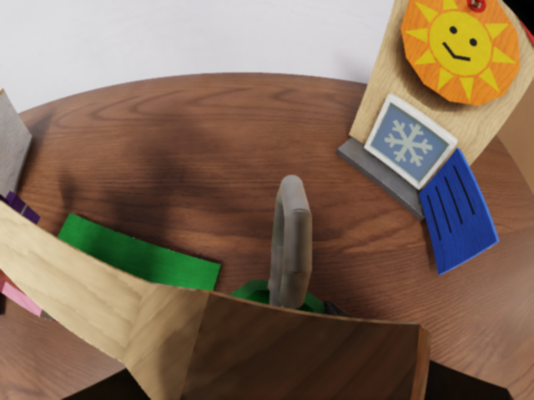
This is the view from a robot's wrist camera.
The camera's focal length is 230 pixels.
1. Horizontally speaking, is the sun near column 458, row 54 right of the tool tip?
yes
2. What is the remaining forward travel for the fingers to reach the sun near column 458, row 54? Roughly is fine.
8 centimeters or so.
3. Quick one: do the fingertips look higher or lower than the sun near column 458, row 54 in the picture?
In the picture, the fingertips appear lower than the sun near column 458, row 54.
